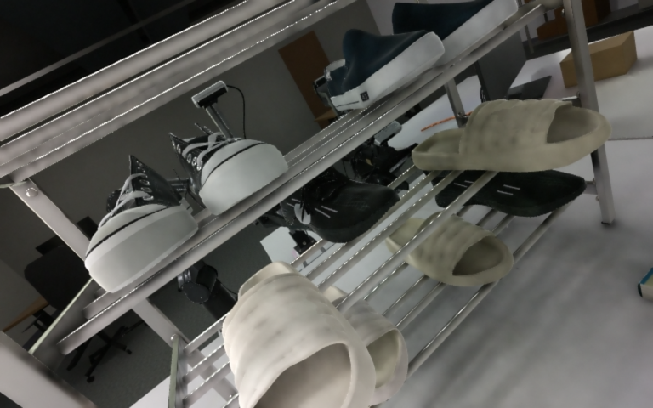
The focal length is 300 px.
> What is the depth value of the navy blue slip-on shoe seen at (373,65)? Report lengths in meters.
0.344m
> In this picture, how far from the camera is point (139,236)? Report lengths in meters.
0.224m
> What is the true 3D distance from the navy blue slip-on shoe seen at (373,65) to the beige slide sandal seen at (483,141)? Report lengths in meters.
0.166m
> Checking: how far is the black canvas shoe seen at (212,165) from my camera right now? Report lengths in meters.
0.250m
